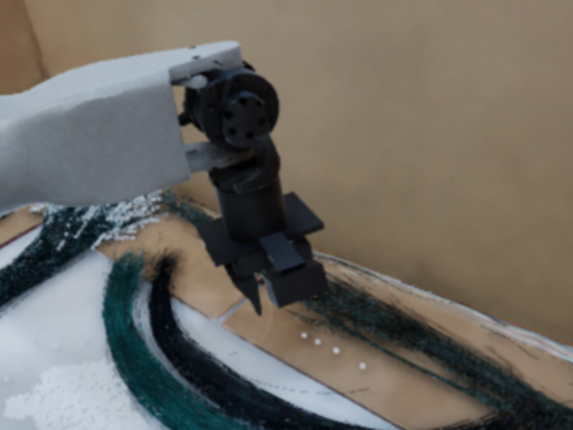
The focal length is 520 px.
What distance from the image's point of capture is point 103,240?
2.569 ft

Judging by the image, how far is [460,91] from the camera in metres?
0.521

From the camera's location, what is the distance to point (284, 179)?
0.698 metres

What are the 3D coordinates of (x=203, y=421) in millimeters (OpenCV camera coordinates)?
(-84, 205, 508)

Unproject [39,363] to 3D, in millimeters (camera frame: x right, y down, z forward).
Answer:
(-305, 186, 595)

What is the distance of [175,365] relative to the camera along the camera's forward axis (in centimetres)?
57.4

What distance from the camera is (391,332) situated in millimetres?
590

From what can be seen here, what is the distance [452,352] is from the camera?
56.7 centimetres

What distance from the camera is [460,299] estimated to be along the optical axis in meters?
0.633

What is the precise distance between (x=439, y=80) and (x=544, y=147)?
102 mm

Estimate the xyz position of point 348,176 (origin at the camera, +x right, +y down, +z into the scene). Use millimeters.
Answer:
(64, -43, 635)

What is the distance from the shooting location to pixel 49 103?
34.7 centimetres

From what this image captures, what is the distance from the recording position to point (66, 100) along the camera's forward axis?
0.346 meters
